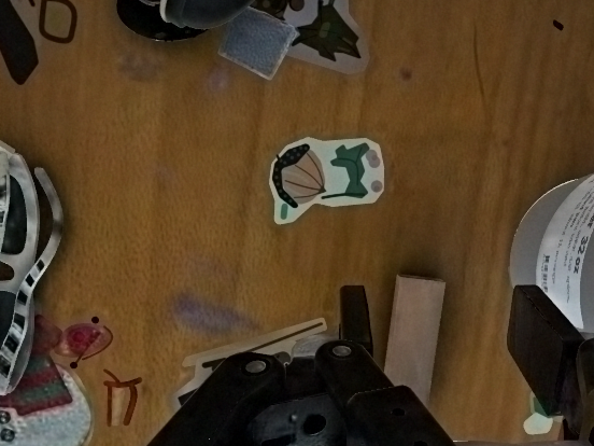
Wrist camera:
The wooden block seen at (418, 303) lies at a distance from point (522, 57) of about 5 inches.
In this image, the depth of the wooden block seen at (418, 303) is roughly 11 inches.
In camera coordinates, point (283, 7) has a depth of 12 inches.
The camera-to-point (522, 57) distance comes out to 12 inches.
